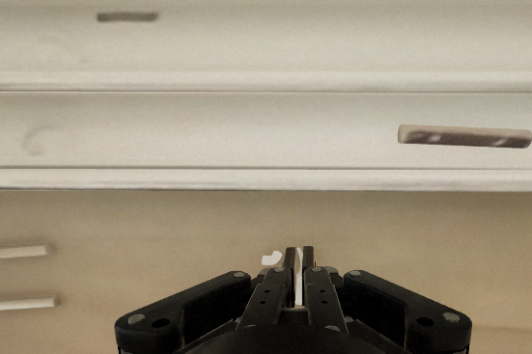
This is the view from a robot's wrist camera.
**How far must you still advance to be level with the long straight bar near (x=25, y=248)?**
About 0.7 cm along the axis.

